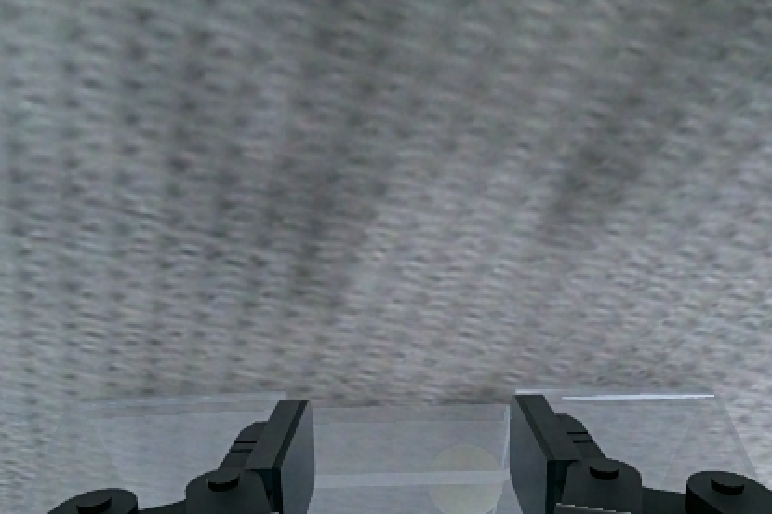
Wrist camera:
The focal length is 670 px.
Q1. Along the approach direction, how far must the gripper still advance to reach the surface at (10, 107)? I need it in mm.
A1. about 14 mm

Q2. How far across, left or right, is the surface at (168, 101) from the jaws? I need it in mm.
A2. left 52 mm

Q3. I need to center on the surface at (10, 107). Shift left or right?
A3. left

